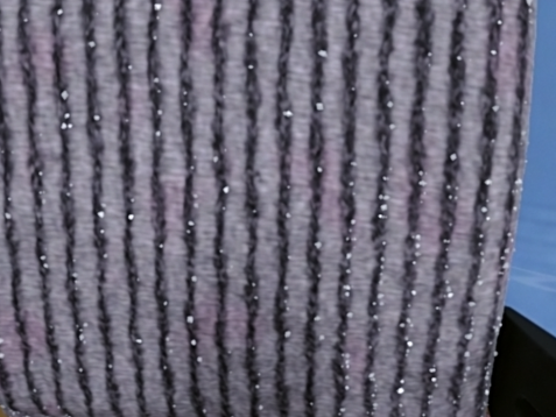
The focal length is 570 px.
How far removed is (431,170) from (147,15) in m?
0.047

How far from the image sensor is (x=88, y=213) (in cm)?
8.4

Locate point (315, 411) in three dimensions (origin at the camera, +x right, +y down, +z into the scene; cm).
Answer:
(0.6, 3.3, 10.0)

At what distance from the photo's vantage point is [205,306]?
3.51 inches

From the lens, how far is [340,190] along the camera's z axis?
0.279 ft

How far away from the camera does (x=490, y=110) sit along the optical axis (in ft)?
0.265

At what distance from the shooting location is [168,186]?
0.274 ft

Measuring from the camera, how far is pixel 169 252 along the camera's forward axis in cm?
8.6

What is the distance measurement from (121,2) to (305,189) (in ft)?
0.128

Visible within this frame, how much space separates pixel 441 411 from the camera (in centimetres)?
10.1

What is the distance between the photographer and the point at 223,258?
0.086 m

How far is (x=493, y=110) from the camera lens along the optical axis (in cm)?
8.1

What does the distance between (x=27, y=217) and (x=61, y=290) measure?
0.50 inches

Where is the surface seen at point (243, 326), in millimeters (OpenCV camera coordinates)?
(-6, 18, 91)

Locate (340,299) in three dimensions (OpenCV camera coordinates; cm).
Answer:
(0.9, 1.3, 8.9)
